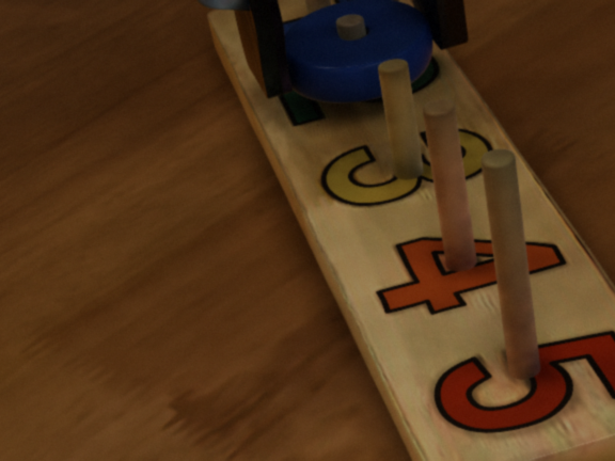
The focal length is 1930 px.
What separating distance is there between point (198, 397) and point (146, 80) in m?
0.146

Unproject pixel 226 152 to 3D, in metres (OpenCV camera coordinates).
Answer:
(-0.021, -0.020, 0.502)

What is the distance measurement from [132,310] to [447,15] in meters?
0.107

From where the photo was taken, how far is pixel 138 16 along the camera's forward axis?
574mm

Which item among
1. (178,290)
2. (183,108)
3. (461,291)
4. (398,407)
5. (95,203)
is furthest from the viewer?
(183,108)

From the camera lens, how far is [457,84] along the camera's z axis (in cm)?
48.8

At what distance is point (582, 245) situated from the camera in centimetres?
42.3

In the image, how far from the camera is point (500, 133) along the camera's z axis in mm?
466

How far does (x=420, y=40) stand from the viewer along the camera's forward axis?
18.59 inches

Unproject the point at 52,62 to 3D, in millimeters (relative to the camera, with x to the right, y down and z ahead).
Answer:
(-73, -49, 558)

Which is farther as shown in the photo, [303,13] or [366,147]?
[303,13]

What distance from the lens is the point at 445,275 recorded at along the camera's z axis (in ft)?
1.382

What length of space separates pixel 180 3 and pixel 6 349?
166mm

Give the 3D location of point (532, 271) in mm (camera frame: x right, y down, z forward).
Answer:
(49, 9, 418)

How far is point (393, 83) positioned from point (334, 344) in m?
0.061

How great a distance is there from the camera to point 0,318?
0.455m

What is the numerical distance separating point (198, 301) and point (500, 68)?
11.8 centimetres

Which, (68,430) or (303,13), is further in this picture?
(303,13)

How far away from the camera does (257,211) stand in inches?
18.74

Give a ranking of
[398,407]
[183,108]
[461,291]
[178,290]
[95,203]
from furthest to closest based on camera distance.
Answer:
[183,108] → [95,203] → [178,290] → [461,291] → [398,407]

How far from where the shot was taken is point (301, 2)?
0.539 metres

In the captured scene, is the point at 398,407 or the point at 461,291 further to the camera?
the point at 461,291

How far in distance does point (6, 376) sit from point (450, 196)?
0.109 meters
